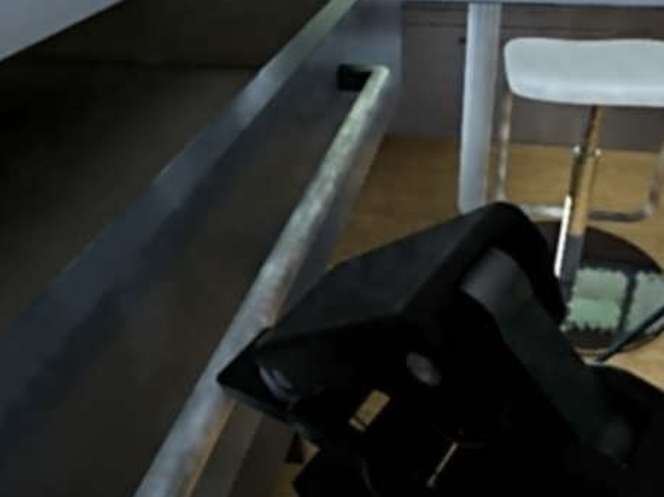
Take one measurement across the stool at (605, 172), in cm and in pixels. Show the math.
Actual size ≈ 67.2 cm
Opposite edges: (590, 355), (616, 39)
Apparent size = √((616 − 590)² + (355 − 39)²) = 317 px
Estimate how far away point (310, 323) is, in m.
0.10
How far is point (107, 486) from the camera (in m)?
0.19
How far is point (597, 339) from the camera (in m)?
1.32
